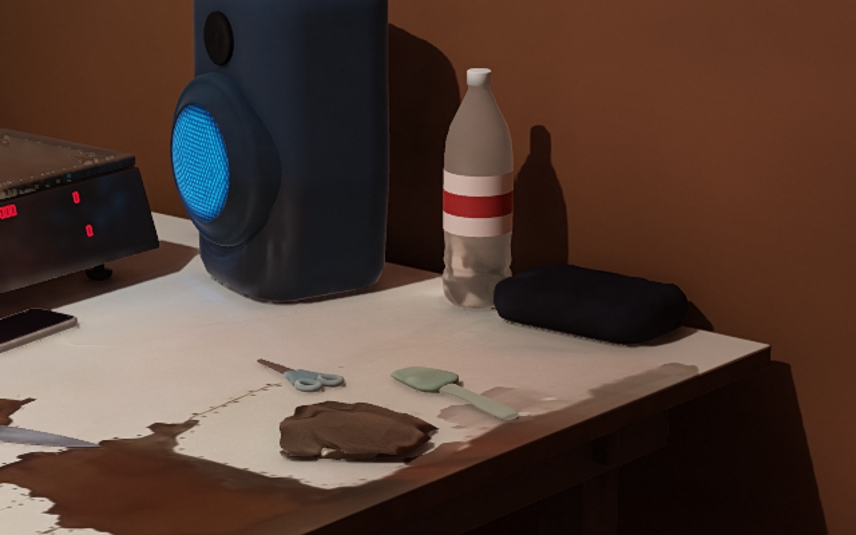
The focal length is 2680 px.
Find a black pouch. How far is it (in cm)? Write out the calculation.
Pixel: (639, 320)
Opposite edges: (496, 286), (684, 320)
Apparent size = √((684 - 496)² + (320 - 286)²) = 191 px
Actual size ≈ 23.6 cm
Depth = focal length · actual size / apparent size = 2680 · 23.6 / 191 = 331.1 cm
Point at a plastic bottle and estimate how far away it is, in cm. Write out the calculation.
Pixel: (475, 241)
Opposite edges: (478, 68), (478, 308)
Apparent size = 308 - 68 = 240 px
Actual size ≈ 30.2 cm
Depth = focal length · actual size / apparent size = 2680 · 30.2 / 240 = 337.2 cm
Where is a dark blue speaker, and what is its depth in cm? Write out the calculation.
Pixel: (323, 157)
Opposite edges: (170, 150), (389, 150)
Apparent size = 389 - 170 = 219 px
Actual size ≈ 28.1 cm
Depth = focal length · actual size / apparent size = 2680 · 28.1 / 219 = 343.9 cm
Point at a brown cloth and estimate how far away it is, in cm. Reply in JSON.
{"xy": [368, 431], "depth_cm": 283.6}
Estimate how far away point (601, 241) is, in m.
3.399
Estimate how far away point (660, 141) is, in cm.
331.1
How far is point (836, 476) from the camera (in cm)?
325.6
